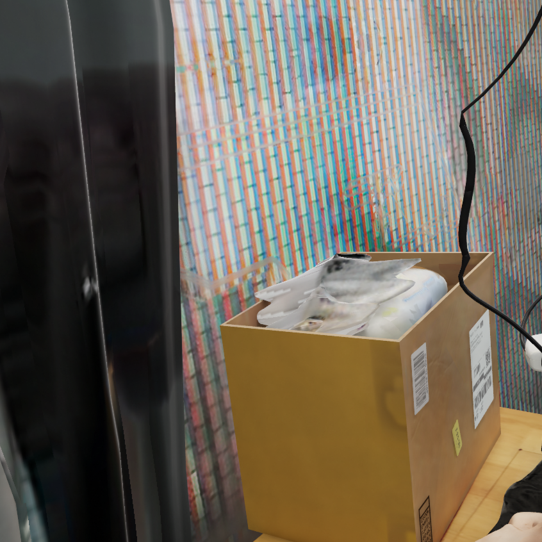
Operator: Any idea how far the open cardboard box located at 307,447 is from the spot at 507,513?
1: 19.6 inches
2: 11.6 inches
3: 56.0 inches
4: 33.1 inches
Robot: 2
Operator: How far from the camera would you say the open cardboard box located at 307,447 is?
1: 156.0 inches
2: 325.2 inches
3: 74.8 inches
4: 35.9 inches
Robot: 4
Operator: What's the camera depth reading for the spot at 471,450?
1: 66.8 inches
2: 25.5 inches
3: 41.3 inches
Robot: 3
Operator: Depth to the spot at 435,337, please.
1: 35.4 inches
2: 8.3 inches
3: 17.1 inches
4: 73.2 inches
Robot: 1
Operator: I'm checking: the spot at 448,414 further than 20 inches from the camera?
1: Yes
2: No
Robot: 1
Operator: How far into the scene is the spot at 257,455, counting from the camera?
1: 22.2 inches
2: 13.0 inches
3: 37.9 inches
4: 64.8 inches
Robot: 3
Operator: What is the depth value of the spot at 507,513?
1: 37.9 inches
2: 78.3 inches
3: 54.4 inches
Robot: 1
